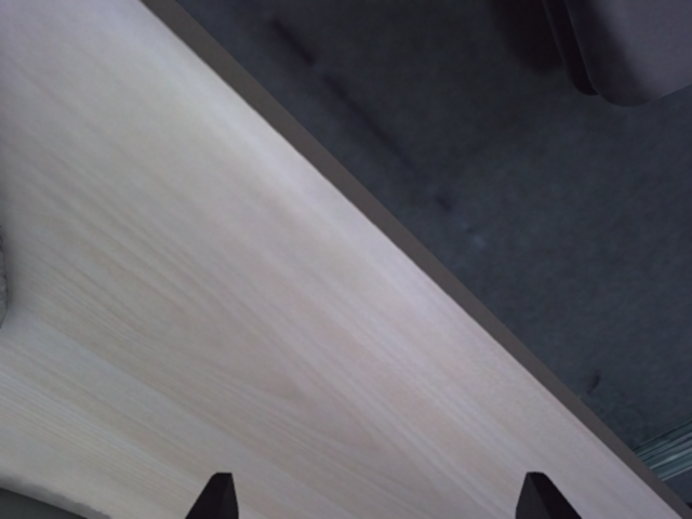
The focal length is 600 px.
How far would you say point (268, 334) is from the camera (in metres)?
0.204

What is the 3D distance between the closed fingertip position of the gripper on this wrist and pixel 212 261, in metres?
0.099

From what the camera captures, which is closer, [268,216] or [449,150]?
[268,216]

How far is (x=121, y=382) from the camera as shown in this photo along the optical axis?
0.218 meters

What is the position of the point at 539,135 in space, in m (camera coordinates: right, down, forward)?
(0.272, -0.174, 0.843)

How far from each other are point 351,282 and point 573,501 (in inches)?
6.14

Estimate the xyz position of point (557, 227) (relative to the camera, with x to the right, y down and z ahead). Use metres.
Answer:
(0.329, -0.050, 0.932)

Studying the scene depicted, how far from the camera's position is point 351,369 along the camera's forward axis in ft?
0.703

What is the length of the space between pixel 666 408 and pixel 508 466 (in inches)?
43.60

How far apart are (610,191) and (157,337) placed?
83.9cm

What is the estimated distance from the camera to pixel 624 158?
863 millimetres

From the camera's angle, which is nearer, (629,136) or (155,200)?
(155,200)

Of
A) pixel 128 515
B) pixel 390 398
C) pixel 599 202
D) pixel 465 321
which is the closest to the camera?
pixel 465 321

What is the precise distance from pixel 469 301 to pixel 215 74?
113 mm

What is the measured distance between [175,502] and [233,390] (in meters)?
0.079

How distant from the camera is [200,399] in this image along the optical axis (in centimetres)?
22.4

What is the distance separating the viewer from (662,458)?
1.177 m

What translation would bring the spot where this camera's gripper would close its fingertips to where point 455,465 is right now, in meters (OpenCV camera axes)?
(0.039, 0.043, 0.137)

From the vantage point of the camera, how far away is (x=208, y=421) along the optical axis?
231mm

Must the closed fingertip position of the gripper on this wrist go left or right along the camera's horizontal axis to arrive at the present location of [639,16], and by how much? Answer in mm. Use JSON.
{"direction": "right", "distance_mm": 263}

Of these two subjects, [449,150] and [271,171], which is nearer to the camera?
[271,171]

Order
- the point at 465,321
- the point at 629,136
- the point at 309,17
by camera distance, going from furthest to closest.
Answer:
1. the point at 629,136
2. the point at 309,17
3. the point at 465,321

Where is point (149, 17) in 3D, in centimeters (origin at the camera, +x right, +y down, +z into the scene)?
(-4.7, -5.8, 14.4)

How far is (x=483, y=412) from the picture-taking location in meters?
0.228

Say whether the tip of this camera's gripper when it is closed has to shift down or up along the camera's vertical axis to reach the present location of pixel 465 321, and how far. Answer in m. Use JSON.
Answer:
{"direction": "up", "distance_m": 0.022}

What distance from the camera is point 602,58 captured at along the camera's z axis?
58.5 cm

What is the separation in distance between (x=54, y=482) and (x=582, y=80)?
647 mm
